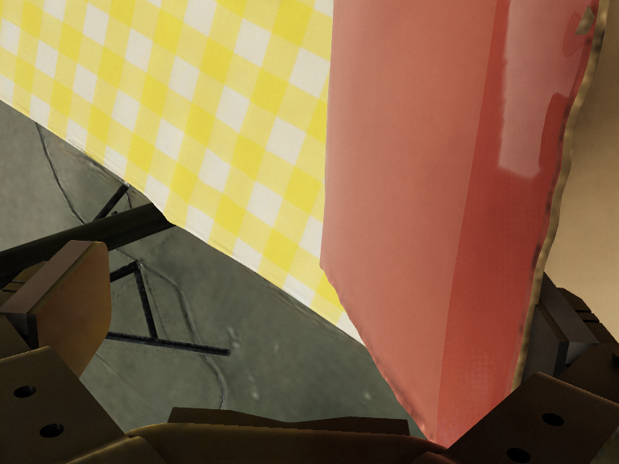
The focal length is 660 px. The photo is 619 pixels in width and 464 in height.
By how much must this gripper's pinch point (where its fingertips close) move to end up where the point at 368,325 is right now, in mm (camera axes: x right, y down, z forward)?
(20, 18, 59)

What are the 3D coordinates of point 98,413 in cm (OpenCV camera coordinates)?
(-2.4, 2.0, 7.4)

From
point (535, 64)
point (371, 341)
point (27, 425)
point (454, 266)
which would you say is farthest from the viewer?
point (371, 341)

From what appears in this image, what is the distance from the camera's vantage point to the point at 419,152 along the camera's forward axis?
0.550ft

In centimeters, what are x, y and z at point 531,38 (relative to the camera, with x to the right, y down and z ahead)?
(4.0, -3.5, 11.9)

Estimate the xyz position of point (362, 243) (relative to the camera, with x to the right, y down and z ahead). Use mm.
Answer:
(17, 4, 217)

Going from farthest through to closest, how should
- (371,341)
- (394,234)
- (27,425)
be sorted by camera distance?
(371,341) → (394,234) → (27,425)

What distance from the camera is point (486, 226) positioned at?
0.442ft

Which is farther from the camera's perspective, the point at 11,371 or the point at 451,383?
the point at 451,383

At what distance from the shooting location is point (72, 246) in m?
0.14

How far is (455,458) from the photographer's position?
2.75 inches

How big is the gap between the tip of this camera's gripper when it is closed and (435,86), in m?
0.06

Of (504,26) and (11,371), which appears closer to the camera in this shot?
(11,371)

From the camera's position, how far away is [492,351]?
13.3 cm

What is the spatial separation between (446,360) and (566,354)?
48 millimetres

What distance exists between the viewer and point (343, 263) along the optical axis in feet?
0.79

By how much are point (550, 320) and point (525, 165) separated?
1.12 inches

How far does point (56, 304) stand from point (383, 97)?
113mm

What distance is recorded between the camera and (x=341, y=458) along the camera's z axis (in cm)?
7.8

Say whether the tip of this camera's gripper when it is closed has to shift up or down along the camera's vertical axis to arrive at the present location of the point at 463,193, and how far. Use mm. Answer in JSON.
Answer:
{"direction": "up", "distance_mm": 20}

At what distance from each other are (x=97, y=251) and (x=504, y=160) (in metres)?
0.08

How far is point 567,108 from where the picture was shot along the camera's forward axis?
11.0cm

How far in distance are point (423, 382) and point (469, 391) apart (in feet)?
0.09

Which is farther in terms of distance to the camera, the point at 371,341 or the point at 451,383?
the point at 371,341

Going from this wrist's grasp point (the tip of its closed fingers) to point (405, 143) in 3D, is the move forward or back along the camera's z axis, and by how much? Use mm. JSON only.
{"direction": "forward", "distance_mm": 24}

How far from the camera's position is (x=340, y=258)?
24.4 centimetres
